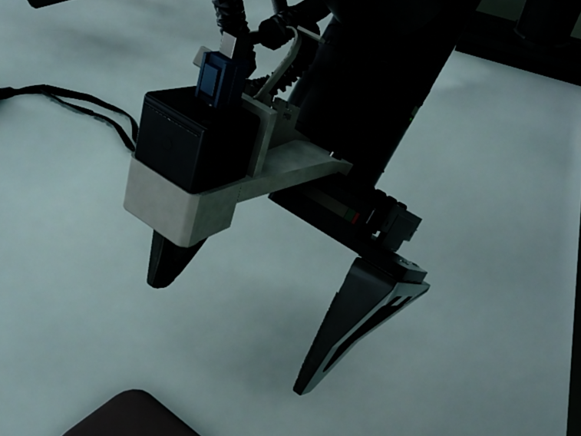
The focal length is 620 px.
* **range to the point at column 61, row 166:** 52.1 centimetres
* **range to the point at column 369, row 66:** 27.1 centimetres
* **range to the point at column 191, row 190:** 20.7 centimetres
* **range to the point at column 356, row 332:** 29.8 centimetres
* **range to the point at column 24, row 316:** 40.7 centimetres
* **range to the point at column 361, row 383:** 39.1 centimetres
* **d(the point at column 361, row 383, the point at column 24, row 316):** 22.0 centimetres
